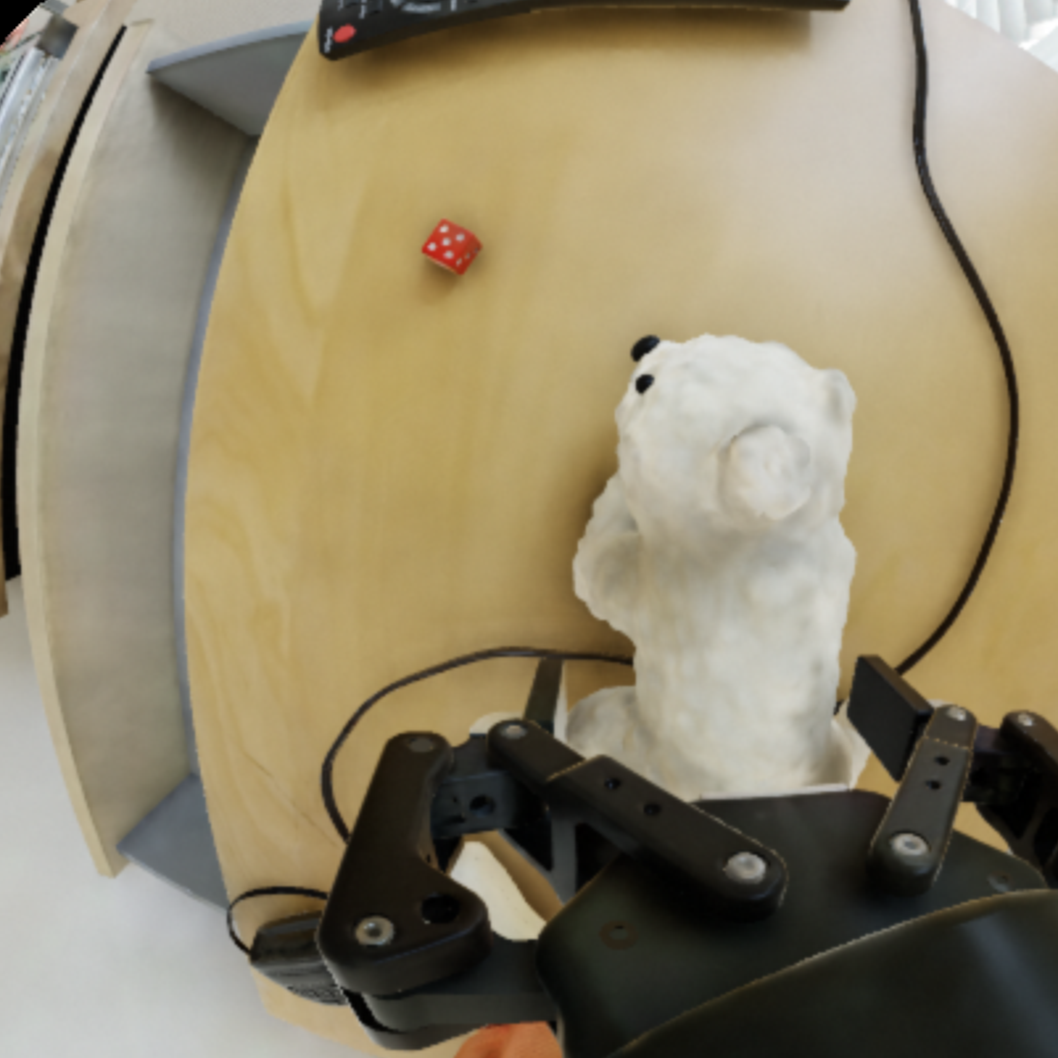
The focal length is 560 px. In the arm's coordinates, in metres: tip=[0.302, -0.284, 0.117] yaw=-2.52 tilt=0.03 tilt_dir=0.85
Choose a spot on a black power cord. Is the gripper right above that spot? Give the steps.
Black power cord: pixel (1006, 362)
Where the gripper would land: (697, 639)
Gap right in the picture ≈ 0.132 m
Gap up in the picture ≈ 0.111 m
Picture right, in the arm's axes = (cos(yaw), sin(yaw)) = (cos(-2.52), sin(-2.52)) = (-0.813, -0.582)
Picture up, in the arm's axes = (-sin(yaw), cos(yaw)) = (0.582, -0.813)
Move = gap right × picture right + gap up × picture up = 0.132 × (-0.813, -0.582) + 0.111 × (0.582, -0.813) = (-0.043, -0.167) m
Goal = tip + move = (0.302, -0.284) + (-0.043, -0.167) = (0.259, -0.451) m
Distance to move = √((-0.043)² + (-0.167)²) = 0.172 m
Lined up (within 0.02 m)? 0.172 ≥ 0.02, so no
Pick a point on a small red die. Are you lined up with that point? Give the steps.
Small red die: pixel (447, 249)
Where the gripper would land: (697, 639)
Gap right in the picture ≈ -0.085 m
Gap up in the picture ≈ 0.137 m
Picture right, in the arm's axes = (cos(yaw), sin(yaw)) = (cos(-2.52), sin(-2.52)) = (-0.813, -0.582)
Picture up, in the arm's axes = (-sin(yaw), cos(yaw)) = (0.582, -0.813)
Move = gap right × picture right + gap up × picture up = -0.085 × (-0.813, -0.582) + 0.137 × (0.582, -0.813) = (0.149, -0.062) m
Goal = tip + move = (0.302, -0.284) + (0.149, -0.062) = (0.451, -0.346) m
Distance to move = √(0.149² + (-0.062)²) = 0.161 m
Lined up (within 0.02 m)? 0.161 ≥ 0.02, so no
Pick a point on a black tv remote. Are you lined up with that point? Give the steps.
Black tv remote: pixel (370, 22)
Where the gripper would land: (697, 639)
Gap right in the picture ≈ -0.120 m
Gap up in the picture ≈ 0.247 m
Picture right, in the arm's axes = (cos(yaw), sin(yaw)) = (cos(-2.52), sin(-2.52)) = (-0.813, -0.582)
Picture up, in the arm's axes = (-sin(yaw), cos(yaw)) = (0.582, -0.813)
Move = gap right × picture right + gap up × picture up = -0.120 × (-0.813, -0.582) + 0.247 × (0.582, -0.813) = (0.241, -0.131) m
Goal = tip + move = (0.302, -0.284) + (0.241, -0.131) = (0.543, -0.415) m
Distance to move = √(0.241² + (-0.131)²) = 0.274 m
Lined up (within 0.02 m)? 0.274 ≥ 0.02, so no
